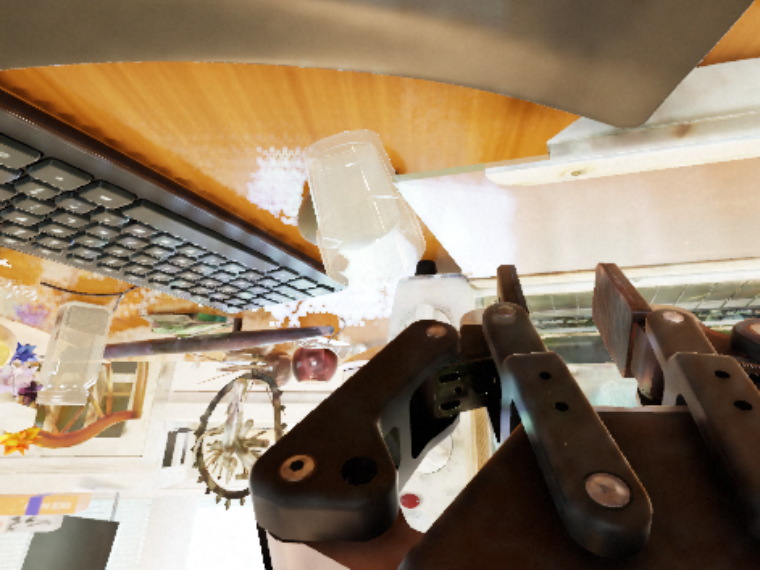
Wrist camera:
<question>From the clear cup at column 383, row 226, how far is the clear jar at column 83, row 360?</question>
<answer>Roughly 47.3 centimetres.</answer>
<question>Could you estimate how far the clear jar at column 83, row 360 is from the camera?</question>
<answer>Estimated at 50.3 centimetres.</answer>
<question>Which is further into the scene, the black keyboard at column 36, row 175 or the long dark rod?</question>
<answer>The long dark rod is the more distant one.</answer>
